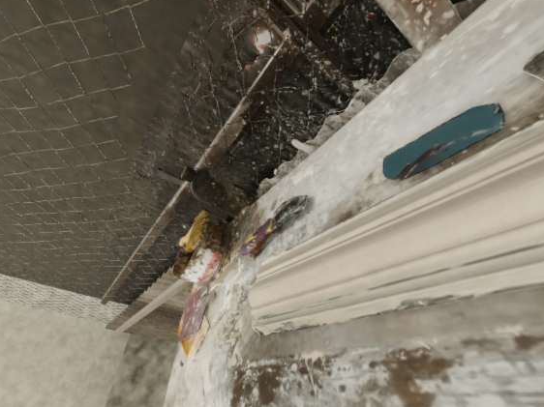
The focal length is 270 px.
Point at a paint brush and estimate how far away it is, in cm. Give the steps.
Location: (202, 218)
Opposite edges: (184, 248), (209, 214)
Size in the image = √((209 - 184)² + (248 - 214)²) = 42 px
True size ≈ 9.6 cm
Distance from the camera = focal length × true size / size in the image = 270 × 9.6 / 42 = 61.7 cm
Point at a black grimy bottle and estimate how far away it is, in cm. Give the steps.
Location: (224, 188)
Opposite edges: (213, 206), (230, 178)
Size in the image = √((230 - 213)² + (206 - 178)²) = 33 px
True size ≈ 7.5 cm
Distance from the camera = focal length × true size / size in the image = 270 × 7.5 / 33 = 61.4 cm
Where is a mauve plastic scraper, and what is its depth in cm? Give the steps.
Location: (199, 305)
Opposite edges: (180, 342), (206, 285)
Size in the image = √((206 - 180)² + (342 - 285)²) = 63 px
True size ≈ 13.8 cm
Distance from the camera = focal length × true size / size in the image = 270 × 13.8 / 63 = 59.1 cm
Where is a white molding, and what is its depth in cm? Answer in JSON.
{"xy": [367, 265], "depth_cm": 25.0}
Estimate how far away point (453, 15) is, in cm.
30.5
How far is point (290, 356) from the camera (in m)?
0.315
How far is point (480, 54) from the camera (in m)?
0.267
